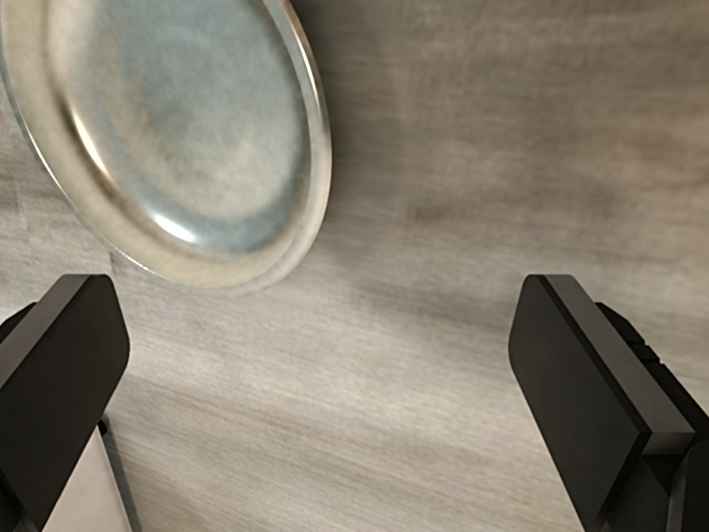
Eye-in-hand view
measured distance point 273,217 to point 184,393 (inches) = 7.2
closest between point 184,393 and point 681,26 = point 681,26
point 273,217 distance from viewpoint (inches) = 8.8
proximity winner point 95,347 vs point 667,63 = point 95,347
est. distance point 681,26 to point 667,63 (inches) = 0.4
